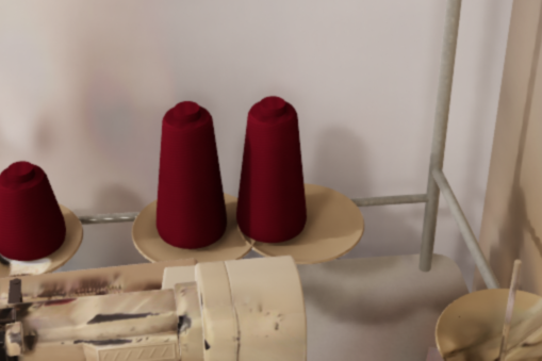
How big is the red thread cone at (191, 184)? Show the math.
Physical span ≈ 12.6 cm
Edges: (191, 101), (191, 249)
Span in the image = 249 − 101 = 148 px
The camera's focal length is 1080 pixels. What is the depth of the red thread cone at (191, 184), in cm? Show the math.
Distance = focal length × physical span ÷ span in the image = 1080 × 12.6 ÷ 148 = 91.9 cm
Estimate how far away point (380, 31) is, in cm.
97.1
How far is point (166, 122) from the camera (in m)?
0.849
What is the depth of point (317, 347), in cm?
93.3
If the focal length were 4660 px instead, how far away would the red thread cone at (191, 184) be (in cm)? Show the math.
Distance = focal length × physical span ÷ span in the image = 4660 × 12.6 ÷ 148 = 396.7 cm
